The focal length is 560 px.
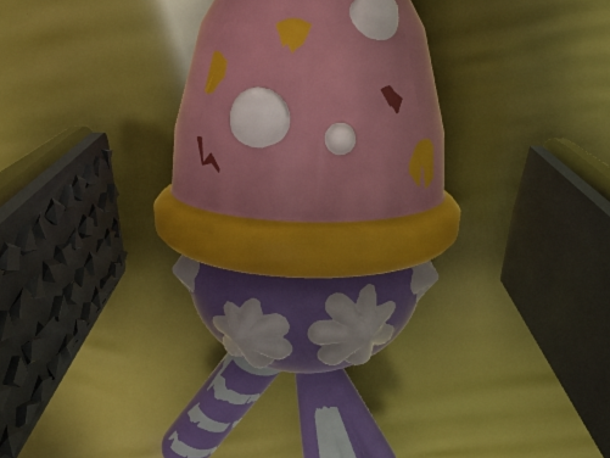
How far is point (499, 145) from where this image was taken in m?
0.104

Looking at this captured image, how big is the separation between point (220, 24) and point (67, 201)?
3.0 cm

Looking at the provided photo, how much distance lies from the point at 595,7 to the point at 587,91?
0.045ft

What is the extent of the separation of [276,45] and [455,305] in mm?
71

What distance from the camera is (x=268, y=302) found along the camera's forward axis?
0.077 metres

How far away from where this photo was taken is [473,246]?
0.366ft

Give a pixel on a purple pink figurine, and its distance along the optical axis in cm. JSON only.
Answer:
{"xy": [294, 166], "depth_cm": 7.0}

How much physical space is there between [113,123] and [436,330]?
77 millimetres

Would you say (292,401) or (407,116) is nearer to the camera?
(407,116)

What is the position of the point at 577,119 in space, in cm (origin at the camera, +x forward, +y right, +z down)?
(10.2, 4.9, -2.0)

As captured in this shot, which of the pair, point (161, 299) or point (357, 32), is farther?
point (161, 299)

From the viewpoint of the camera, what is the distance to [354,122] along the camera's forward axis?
7.0 cm

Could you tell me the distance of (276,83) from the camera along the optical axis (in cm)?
6.9

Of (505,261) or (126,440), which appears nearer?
(505,261)

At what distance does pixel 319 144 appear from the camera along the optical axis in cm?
6.9

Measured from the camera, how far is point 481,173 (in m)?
0.106

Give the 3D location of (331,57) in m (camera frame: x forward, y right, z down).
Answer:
(0.068, 0.003, -0.021)

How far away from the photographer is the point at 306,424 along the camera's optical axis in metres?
0.099
